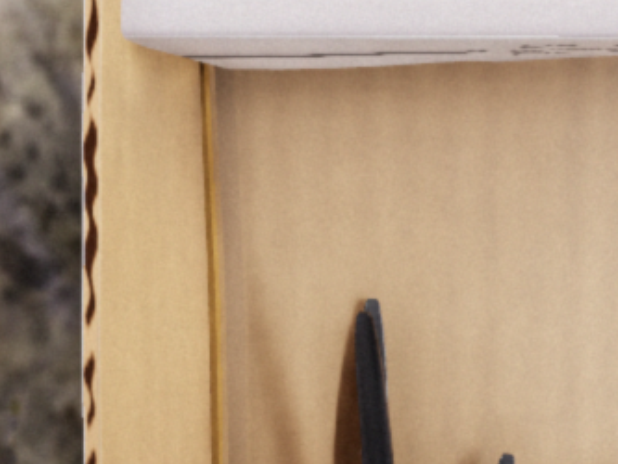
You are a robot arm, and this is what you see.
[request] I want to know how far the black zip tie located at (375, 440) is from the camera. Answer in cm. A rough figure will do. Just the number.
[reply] 15
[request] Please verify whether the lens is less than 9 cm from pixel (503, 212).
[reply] No.
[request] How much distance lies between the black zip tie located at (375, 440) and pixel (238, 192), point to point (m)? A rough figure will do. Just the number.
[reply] 0.04
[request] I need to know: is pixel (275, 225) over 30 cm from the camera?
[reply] No.
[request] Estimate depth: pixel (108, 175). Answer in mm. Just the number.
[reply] 125
